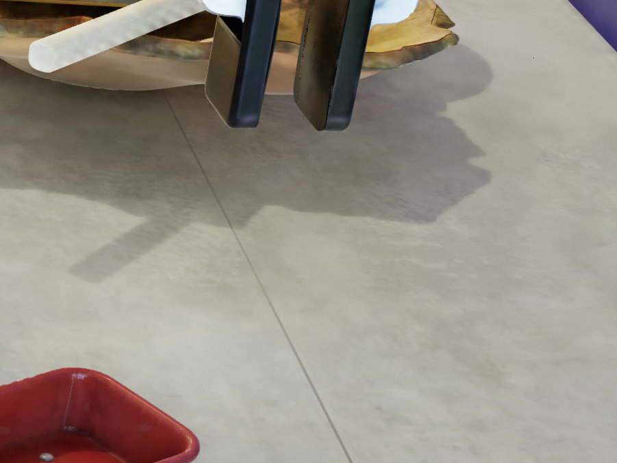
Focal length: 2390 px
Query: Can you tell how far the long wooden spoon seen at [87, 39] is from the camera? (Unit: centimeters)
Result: 76.3
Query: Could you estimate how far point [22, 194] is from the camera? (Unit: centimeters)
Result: 80.2
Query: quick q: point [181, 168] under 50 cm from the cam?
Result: no
